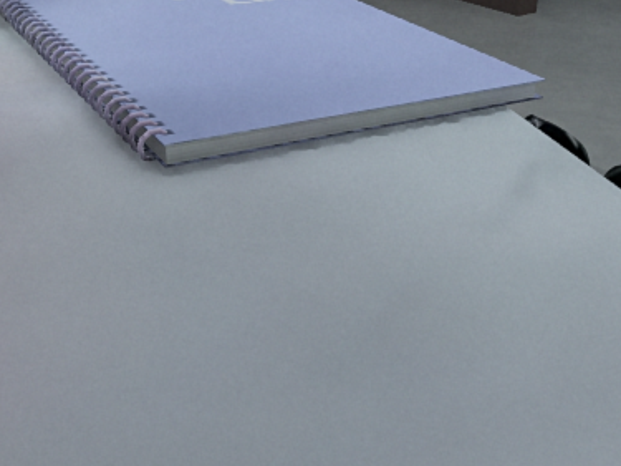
In this picture, how far from the camera is the light purple spiral notebook at pixel (307, 55)? Answer in m.
0.423 meters

How much distance separates the camera from the surface at (414, 115)? Answer in m.
0.373 meters

What's the depth of the surface at (277, 108) in this frame? Answer in m.
0.357 meters

How far into the scene is the surface at (199, 38), counting from the camera? Answer in m.
0.443 meters

